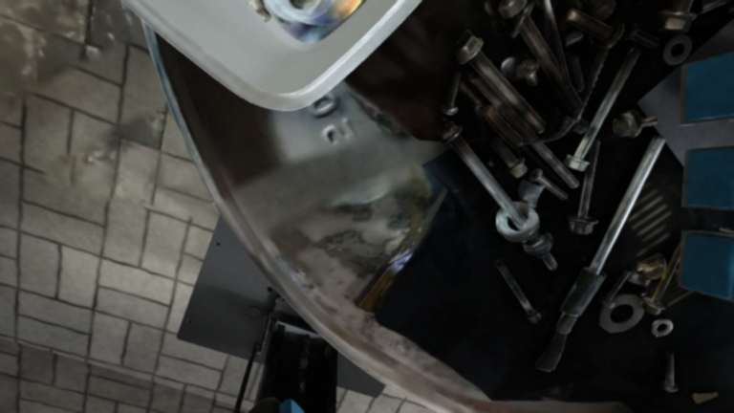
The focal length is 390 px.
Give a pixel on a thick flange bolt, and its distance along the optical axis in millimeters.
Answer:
[462,48], 165 millimeters

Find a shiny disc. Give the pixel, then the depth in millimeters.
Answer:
(345, 10), 159 millimeters

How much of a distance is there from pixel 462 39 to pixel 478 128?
46mm

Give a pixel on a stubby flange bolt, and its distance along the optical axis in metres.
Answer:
(633, 127), 0.184 metres

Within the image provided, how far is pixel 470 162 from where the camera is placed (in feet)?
0.621

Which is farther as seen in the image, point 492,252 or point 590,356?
point 590,356

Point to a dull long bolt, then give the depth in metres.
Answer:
[569, 98], 0.183 metres

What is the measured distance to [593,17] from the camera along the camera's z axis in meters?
0.176

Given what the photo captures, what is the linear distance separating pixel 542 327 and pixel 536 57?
0.533 ft

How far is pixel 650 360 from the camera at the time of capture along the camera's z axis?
25.9 centimetres

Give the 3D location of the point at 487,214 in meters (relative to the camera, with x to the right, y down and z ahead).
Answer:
(0.065, 0.004, 0.209)

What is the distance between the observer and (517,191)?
0.204 metres

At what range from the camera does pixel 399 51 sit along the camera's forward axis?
6.94 inches

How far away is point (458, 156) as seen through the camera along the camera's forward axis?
197 mm

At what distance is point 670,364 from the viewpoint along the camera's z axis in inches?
9.95

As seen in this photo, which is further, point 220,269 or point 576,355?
point 220,269

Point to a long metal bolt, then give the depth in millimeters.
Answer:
(529, 227), 201 millimeters

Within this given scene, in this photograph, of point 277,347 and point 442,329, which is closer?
point 442,329

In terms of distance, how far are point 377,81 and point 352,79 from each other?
12 millimetres

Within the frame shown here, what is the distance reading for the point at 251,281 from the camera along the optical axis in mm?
836

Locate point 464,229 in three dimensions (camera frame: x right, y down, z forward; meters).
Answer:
(0.053, 0.013, 0.211)

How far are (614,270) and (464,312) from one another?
3.63 inches
